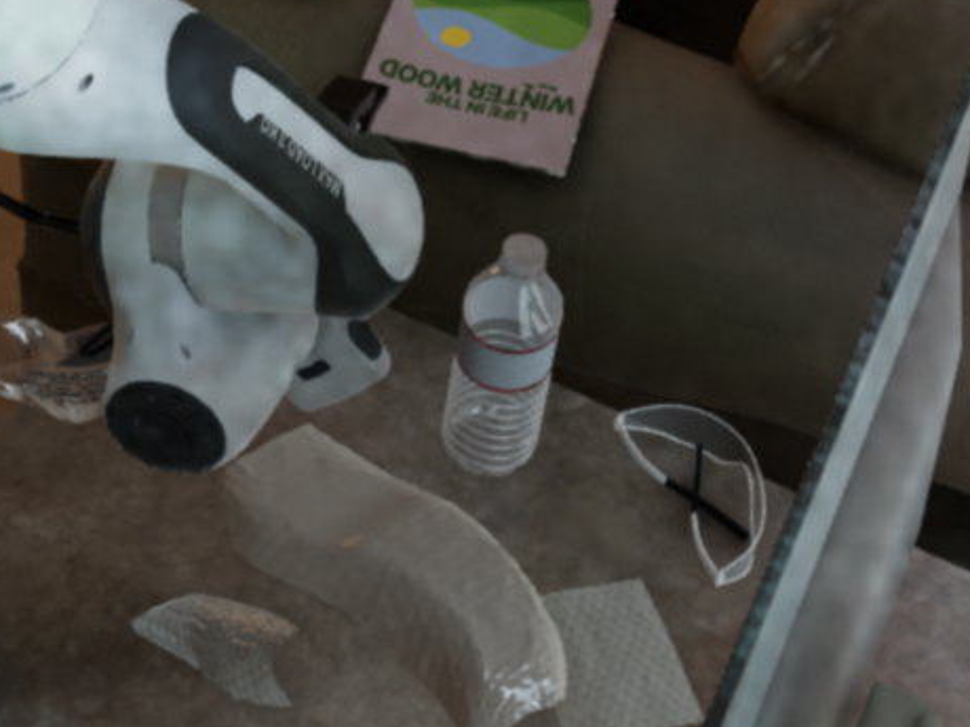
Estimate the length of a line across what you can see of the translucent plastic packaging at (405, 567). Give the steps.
Actual size ~ 9.4 cm
Edges: (360, 623), (457, 506)
Size in pixels = sqrt((457 - 360)**2 + (623 - 506)**2) = 152 px
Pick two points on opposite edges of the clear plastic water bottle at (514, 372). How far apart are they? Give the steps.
Actual size ~ 6.4 cm
Edges: (453, 361), (550, 379)
Size in pixels = sqrt((550 - 453)**2 + (379 - 361)**2) = 99 px
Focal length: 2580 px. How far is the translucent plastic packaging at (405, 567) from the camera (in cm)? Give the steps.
Distance = focal length * actual size / size in pixels = 2580 * 9.4 / 152 = 159.6 cm
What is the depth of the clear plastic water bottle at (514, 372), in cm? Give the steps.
Distance = focal length * actual size / size in pixels = 2580 * 6.4 / 99 = 166.8 cm
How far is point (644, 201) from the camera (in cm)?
173.9
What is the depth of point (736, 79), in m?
1.839
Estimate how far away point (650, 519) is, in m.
1.706
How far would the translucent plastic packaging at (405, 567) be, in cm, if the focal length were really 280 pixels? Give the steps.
Distance = focal length * actual size / size in pixels = 280 * 9.4 / 152 = 17.3 cm
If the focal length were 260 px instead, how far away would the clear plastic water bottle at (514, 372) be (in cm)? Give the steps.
Distance = focal length * actual size / size in pixels = 260 * 6.4 / 99 = 16.8 cm
